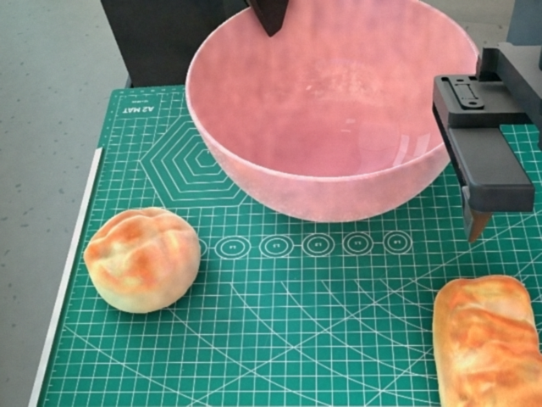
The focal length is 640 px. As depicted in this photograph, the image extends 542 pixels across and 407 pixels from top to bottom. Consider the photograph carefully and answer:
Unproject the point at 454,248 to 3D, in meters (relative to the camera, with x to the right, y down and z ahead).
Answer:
(0.131, 0.032, 0.455)

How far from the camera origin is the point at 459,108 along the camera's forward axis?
263 mm

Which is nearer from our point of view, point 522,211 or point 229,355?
point 522,211

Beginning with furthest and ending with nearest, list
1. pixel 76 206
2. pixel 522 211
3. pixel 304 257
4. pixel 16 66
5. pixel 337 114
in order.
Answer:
1. pixel 16 66
2. pixel 76 206
3. pixel 337 114
4. pixel 304 257
5. pixel 522 211

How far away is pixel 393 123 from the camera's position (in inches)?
20.06

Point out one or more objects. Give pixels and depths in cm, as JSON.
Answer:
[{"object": "light brown bread", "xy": [131, 267], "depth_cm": 42.4}]

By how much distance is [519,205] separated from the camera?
8.42 inches

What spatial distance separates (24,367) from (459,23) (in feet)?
4.417

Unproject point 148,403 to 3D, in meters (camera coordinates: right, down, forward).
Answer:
(-0.079, 0.129, 0.413)

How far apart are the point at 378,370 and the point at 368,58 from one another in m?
0.250

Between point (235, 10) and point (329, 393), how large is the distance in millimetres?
538

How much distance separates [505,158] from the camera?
0.753 ft

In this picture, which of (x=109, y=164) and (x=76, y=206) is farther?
(x=76, y=206)

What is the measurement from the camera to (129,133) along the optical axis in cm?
56.1

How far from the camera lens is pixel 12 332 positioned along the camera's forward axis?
1294 mm

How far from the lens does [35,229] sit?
4.745 feet

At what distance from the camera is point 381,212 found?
421mm

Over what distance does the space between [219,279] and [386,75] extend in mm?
213
